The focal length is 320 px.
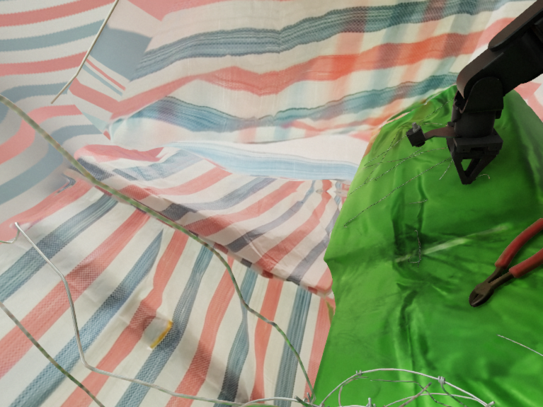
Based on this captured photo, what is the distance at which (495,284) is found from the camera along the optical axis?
0.441 m

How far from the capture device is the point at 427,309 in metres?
0.499

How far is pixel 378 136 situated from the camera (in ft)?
3.589

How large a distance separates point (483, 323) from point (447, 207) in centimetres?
25.3

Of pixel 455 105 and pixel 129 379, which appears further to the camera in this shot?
pixel 455 105

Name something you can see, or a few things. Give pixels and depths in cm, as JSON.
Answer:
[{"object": "red handled pliers", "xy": [487, 291], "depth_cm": 43.9}]

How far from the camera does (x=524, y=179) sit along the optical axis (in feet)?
1.730

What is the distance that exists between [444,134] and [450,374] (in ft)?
1.241

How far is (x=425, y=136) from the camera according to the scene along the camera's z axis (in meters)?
0.580

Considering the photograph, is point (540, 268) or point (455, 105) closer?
point (540, 268)

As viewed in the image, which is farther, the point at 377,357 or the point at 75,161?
the point at 377,357

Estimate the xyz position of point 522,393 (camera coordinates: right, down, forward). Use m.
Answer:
(0.261, 0.197, 0.333)

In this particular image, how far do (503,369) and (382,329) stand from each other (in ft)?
0.616

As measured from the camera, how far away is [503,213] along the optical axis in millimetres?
535

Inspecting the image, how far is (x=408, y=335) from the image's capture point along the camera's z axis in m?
0.487

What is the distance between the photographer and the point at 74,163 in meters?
0.081

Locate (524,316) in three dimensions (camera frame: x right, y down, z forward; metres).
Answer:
(0.307, 0.137, 0.389)

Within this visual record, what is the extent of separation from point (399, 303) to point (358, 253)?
19.6cm
